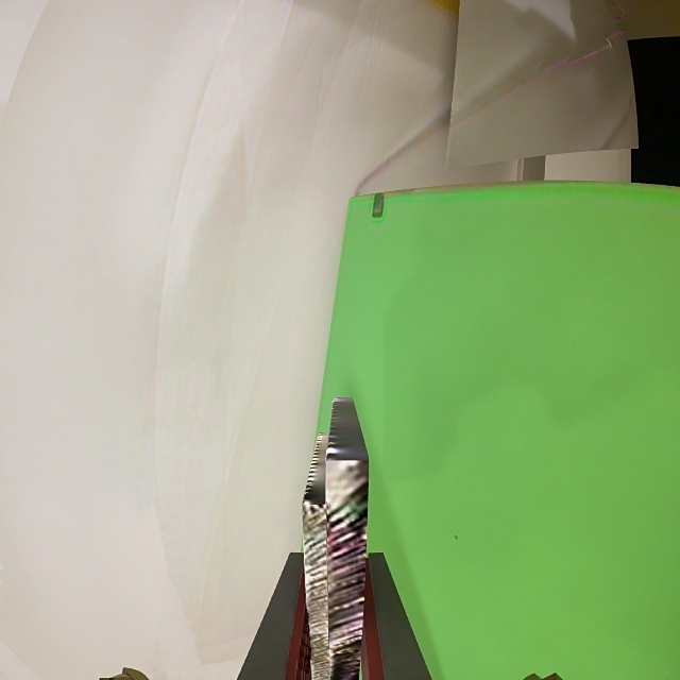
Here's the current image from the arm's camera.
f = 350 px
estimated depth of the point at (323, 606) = 0.070 m
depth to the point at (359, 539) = 0.064 m
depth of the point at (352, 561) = 0.065 m
